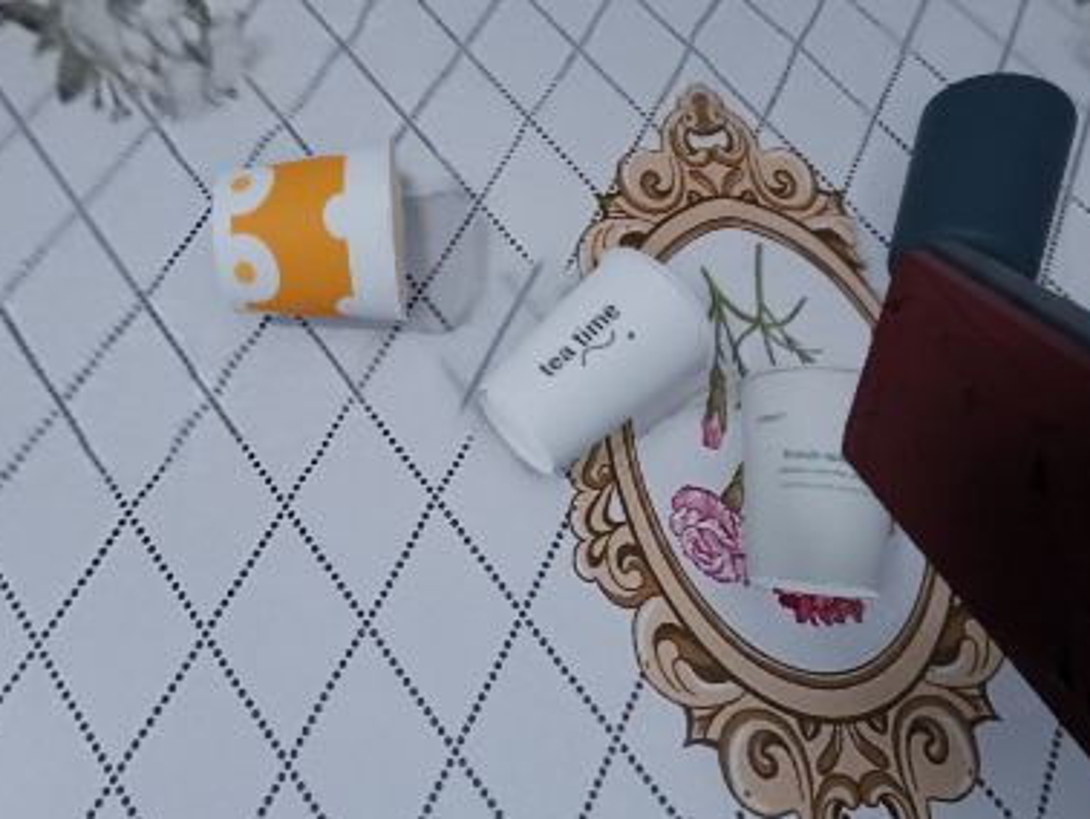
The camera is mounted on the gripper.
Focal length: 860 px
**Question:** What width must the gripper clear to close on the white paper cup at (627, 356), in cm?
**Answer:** 5.8 centimetres

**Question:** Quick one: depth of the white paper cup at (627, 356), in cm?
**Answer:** 36.3 centimetres

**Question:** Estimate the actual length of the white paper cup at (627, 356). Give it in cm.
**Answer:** 10.7 centimetres

